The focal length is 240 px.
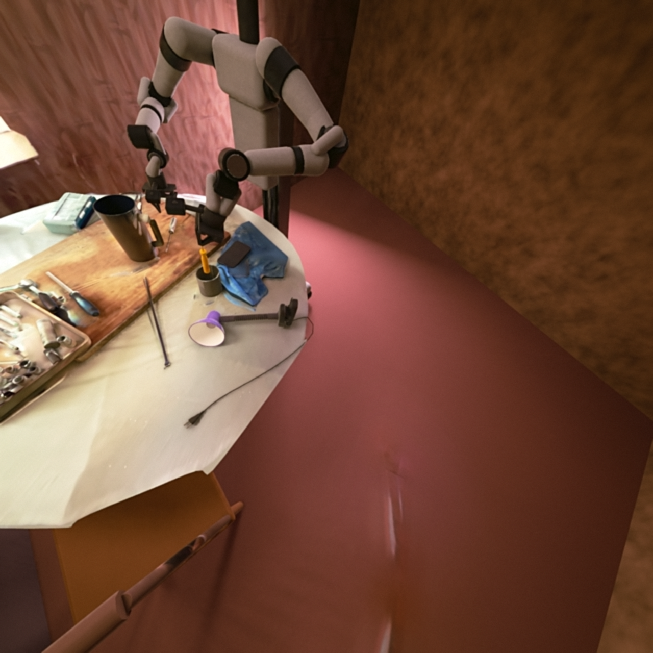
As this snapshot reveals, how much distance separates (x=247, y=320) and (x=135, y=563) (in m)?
0.796

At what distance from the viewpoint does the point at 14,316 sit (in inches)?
28.38

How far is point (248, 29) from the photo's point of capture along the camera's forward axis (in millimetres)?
697

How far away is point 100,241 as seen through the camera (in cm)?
92.6

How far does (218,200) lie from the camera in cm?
61.4

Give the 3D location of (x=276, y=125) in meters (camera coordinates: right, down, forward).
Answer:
(-0.183, -0.739, 0.888)

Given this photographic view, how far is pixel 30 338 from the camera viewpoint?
696mm

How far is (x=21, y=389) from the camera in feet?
2.013

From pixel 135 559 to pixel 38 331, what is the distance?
0.738 metres

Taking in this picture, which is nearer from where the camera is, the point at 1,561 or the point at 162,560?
the point at 162,560

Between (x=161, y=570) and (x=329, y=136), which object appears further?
(x=329, y=136)

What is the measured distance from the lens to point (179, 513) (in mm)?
797

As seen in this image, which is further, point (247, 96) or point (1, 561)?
point (1, 561)

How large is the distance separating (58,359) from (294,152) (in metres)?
0.842

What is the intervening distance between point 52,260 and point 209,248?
0.507 meters

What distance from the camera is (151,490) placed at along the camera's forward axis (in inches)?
32.12

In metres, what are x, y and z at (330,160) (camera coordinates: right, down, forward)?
(0.012, -0.468, 0.681)
